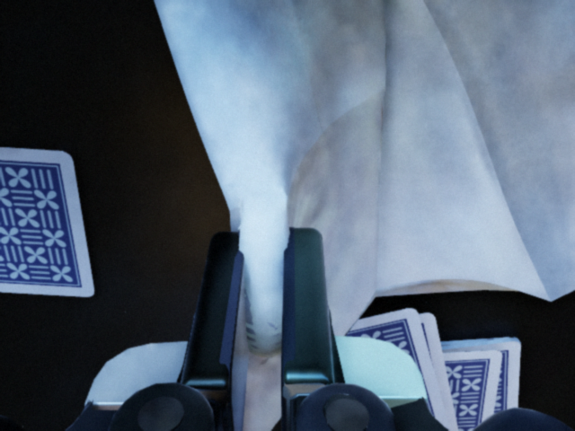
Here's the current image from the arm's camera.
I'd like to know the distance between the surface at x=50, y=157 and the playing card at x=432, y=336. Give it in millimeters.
About 153 millimetres
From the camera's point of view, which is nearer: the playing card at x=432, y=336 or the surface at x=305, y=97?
The surface at x=305, y=97
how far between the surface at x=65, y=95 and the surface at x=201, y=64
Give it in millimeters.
About 94 millimetres
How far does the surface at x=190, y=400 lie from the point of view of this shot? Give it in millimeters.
About 64 millimetres
